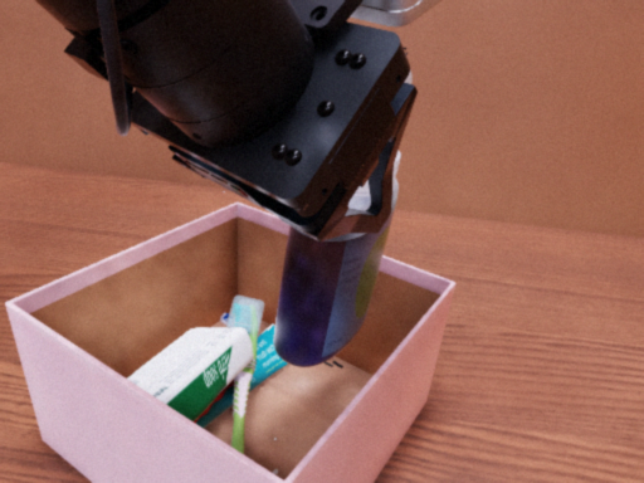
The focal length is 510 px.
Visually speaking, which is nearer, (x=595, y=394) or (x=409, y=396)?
(x=409, y=396)

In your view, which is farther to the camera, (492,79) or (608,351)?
(492,79)

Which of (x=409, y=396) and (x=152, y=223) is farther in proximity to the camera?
(x=152, y=223)

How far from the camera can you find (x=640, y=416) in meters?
0.377

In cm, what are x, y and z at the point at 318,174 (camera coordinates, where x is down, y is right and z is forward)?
(-2.1, -0.1, 15.6)

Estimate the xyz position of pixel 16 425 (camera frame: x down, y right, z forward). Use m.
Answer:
(0.118, -0.195, 0.325)

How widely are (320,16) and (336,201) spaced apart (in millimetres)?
63

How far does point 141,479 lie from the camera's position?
0.251 m

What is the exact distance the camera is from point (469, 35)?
0.588 meters

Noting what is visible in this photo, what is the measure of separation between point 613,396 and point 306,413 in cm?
24.0

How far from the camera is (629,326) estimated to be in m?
0.482

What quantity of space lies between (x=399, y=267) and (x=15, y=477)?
26.2 cm

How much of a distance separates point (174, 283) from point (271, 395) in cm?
10.7

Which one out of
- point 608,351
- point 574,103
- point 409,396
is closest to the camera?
point 409,396

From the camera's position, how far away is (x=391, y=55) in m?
0.160

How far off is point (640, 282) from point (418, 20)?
0.385 m

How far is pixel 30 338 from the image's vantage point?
0.869 ft

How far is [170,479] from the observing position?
0.765 ft

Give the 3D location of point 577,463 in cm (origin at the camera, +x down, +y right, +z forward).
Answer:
(14.6, 16.8, 33.4)

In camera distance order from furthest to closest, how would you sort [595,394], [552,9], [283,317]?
1. [552,9]
2. [595,394]
3. [283,317]

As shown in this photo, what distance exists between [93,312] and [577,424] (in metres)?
0.340

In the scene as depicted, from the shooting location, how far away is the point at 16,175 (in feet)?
2.239

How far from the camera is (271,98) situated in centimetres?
16.0
